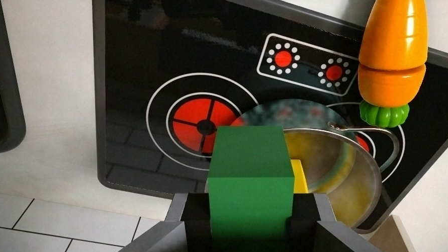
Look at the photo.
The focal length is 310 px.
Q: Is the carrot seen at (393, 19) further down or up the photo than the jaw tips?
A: Up
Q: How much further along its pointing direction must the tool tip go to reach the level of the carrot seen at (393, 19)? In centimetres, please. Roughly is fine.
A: 8 centimetres
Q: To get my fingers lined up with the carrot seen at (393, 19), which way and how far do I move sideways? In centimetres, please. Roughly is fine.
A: Right: 7 centimetres
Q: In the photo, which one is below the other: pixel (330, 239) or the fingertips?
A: Pixel (330, 239)
